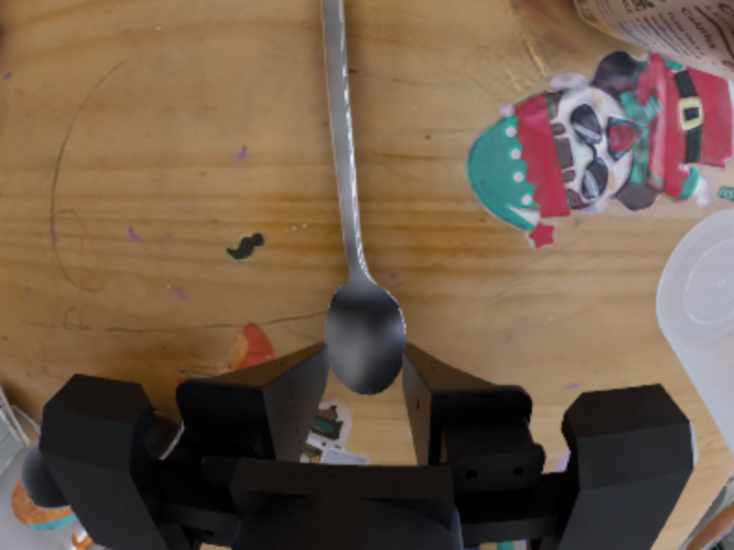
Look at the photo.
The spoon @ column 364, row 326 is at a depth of 19.1 cm.
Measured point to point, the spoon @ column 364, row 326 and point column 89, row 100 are 17.0 cm apart.
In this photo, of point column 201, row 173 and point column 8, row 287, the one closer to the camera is point column 201, row 173.
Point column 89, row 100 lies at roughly 18.3 cm from the camera.
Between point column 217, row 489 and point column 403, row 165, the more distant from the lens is point column 403, row 165.
